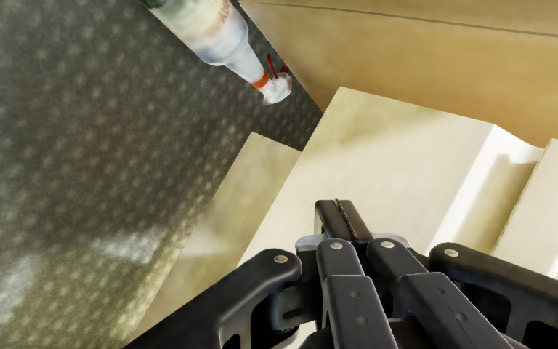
Determine the left-right offset of the spray bottle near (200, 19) from the fingertips. Measure in centimetres. Tell me briefly.

Looks like 9.8 cm left.

In the gripper frame, how far must I translate up or down so I'm aligned with pixel (541, 92), in centimetres? Tell me briefly.

Around 2.7 cm up, I think.

How far apart are the fingertips and pixel (397, 54), in centimetres? Answer in a sentence.

The gap is 29.1 cm.

Say whether pixel (548, 116) is less than 52 cm from the pincer tips. Return a boolean.

True

